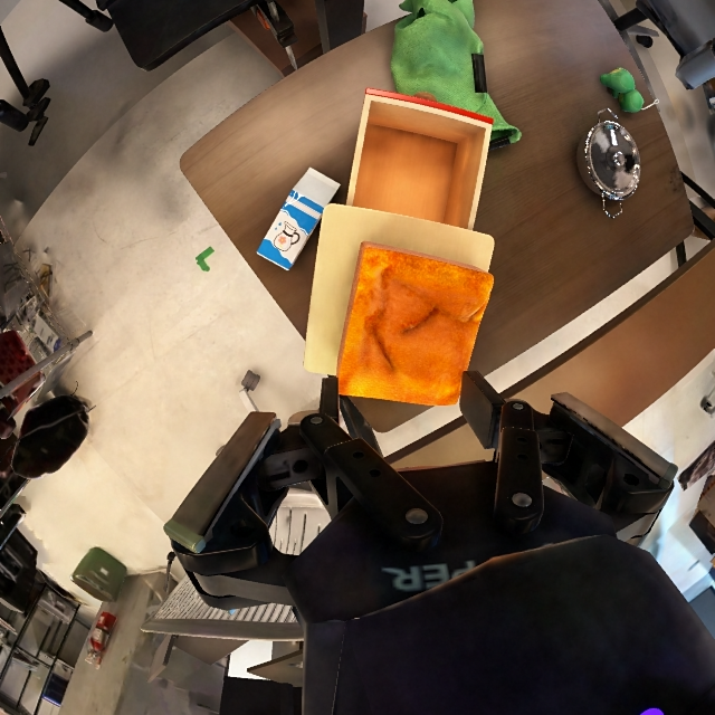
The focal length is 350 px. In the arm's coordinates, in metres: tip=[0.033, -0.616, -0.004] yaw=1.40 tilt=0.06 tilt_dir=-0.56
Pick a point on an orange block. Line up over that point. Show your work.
Orange block: at (426, 348)
Going straight down, the gripper lands at: (384, 333)
Gap right in the picture ≈ 0.029 m
Gap up in the picture ≈ -0.011 m
Picture right, in the arm's axes = (cos(yaw), sin(yaw)) = (cos(1.40), sin(1.40)) = (0.170, 0.985)
Picture up, in the arm's axes = (-sin(yaw), cos(yaw)) = (-0.985, 0.170)
Move = gap right * picture right + gap up * picture up = 0.029 * (0.170, 0.985) + (-0.011) * (-0.985, 0.170) = (0.016, 0.027) m
New position = tip + move = (0.033, -0.616) + (0.016, 0.027) = (0.049, -0.589) m
Length of the move = sqrt(0.016^2 + 0.027^2) = 0.031 m
Lined up to begin with (within 0.02 m)? 0.031 >= 0.02, so no
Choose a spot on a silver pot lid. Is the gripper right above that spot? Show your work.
Silver pot lid: at (623, 162)
Going straight down, the gripper lands at: (384, 333)
Gap right in the picture ≈ 0.315 m
Gap up in the picture ≈ 0.174 m
Picture right, in the arm's axes = (cos(yaw), sin(yaw)) = (cos(1.40), sin(1.40)) = (0.170, 0.985)
Picture up, in the arm's axes = (-sin(yaw), cos(yaw)) = (-0.985, 0.170)
Move = gap right * picture right + gap up * picture up = 0.315 * (0.170, 0.985) + 0.174 * (-0.985, 0.170) = (-0.118, 0.340) m
New position = tip + move = (0.033, -0.616) + (-0.118, 0.340) = (-0.085, -0.276) m
Length of the move = sqrt((-0.118)^2 + 0.340^2) = 0.360 m
Lined up (within 0.02 m)? 0.360 >= 0.02, so no
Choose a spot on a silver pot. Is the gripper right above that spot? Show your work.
Silver pot: at (582, 155)
Going straight down, the gripper lands at: (384, 333)
Gap right in the picture ≈ 0.264 m
Gap up in the picture ≈ 0.173 m
Picture right, in the arm's axes = (cos(yaw), sin(yaw)) = (cos(1.40), sin(1.40)) = (0.170, 0.985)
Picture up, in the arm's axes = (-sin(yaw), cos(yaw)) = (-0.985, 0.170)
Move = gap right * picture right + gap up * picture up = 0.264 * (0.170, 0.985) + 0.173 * (-0.985, 0.170) = (-0.126, 0.289) m
New position = tip + move = (0.033, -0.616) + (-0.126, 0.289) = (-0.093, -0.327) m
Length of the move = sqrt((-0.126)^2 + 0.289^2) = 0.315 m
Lined up (within 0.02 m)? 0.315 >= 0.02, so no
